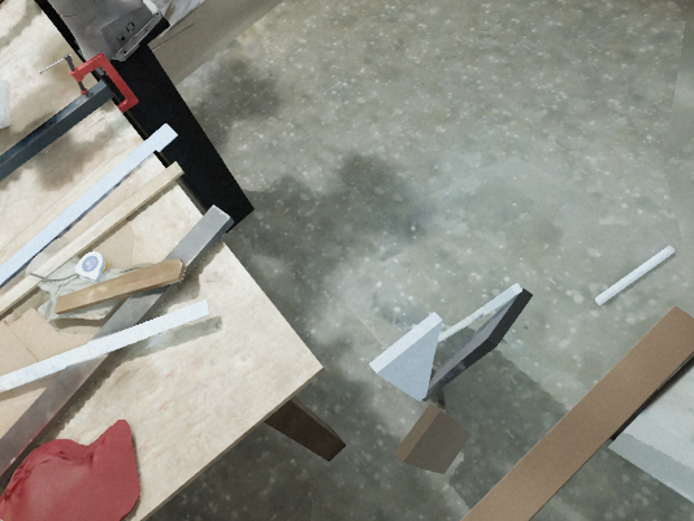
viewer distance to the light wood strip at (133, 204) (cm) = 117.0
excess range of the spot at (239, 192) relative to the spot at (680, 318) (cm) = 110.8
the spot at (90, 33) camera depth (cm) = 131.1
